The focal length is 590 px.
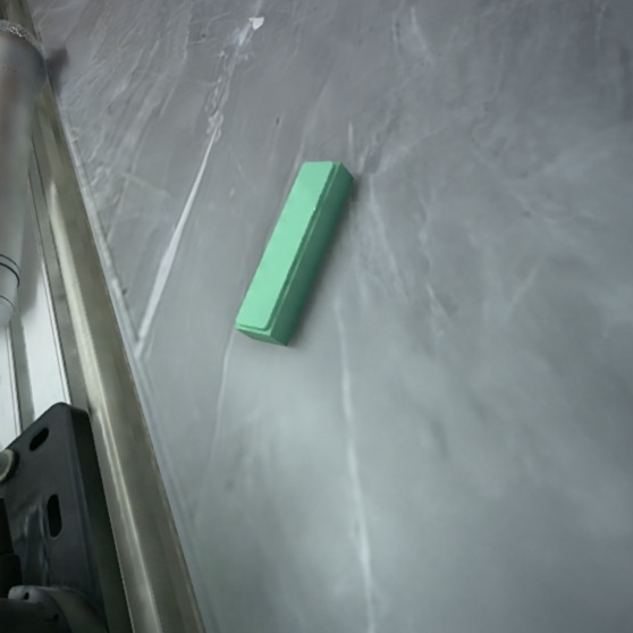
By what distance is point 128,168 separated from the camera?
0.293 m

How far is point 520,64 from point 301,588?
168mm

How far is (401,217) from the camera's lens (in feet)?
0.612

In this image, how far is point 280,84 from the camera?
253 mm

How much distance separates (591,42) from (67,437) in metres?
0.218

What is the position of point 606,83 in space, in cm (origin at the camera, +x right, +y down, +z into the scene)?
(8.2, -6.6, 16.7)

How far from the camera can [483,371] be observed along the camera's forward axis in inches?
5.95

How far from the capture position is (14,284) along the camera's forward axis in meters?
0.296

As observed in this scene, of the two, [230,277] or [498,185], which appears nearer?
[498,185]

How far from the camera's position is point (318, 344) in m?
0.183

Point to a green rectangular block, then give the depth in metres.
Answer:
(309, 211), 0.193 metres

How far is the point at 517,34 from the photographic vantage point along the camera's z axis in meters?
0.192

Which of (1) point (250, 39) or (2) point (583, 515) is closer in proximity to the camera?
(2) point (583, 515)

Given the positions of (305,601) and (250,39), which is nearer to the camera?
(305,601)

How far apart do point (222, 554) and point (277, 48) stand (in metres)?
0.212

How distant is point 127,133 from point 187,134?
2.05 inches

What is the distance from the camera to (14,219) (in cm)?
31.2

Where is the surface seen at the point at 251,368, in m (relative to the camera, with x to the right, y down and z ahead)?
(-0.021, 0.017, 0.193)
